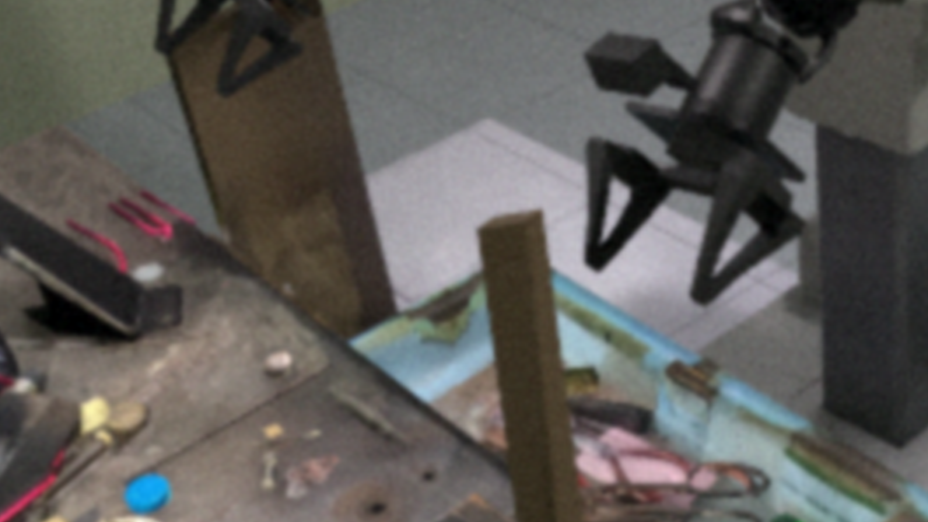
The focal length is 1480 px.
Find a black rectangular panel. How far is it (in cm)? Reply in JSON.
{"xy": [120, 313], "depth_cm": 122.6}
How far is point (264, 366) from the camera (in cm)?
116.4
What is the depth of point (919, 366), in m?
1.64
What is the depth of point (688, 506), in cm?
111.7
